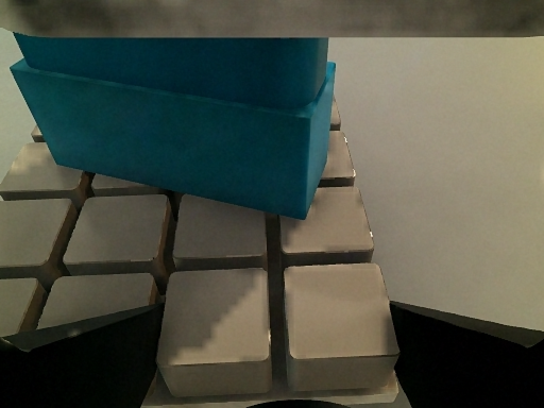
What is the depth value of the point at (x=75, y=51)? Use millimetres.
117

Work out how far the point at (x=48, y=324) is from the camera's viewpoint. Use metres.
0.109

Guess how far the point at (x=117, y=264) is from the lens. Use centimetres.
12.4

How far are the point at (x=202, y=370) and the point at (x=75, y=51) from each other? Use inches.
3.6

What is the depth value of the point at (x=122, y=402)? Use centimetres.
8.9

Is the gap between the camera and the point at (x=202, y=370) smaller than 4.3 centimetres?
no

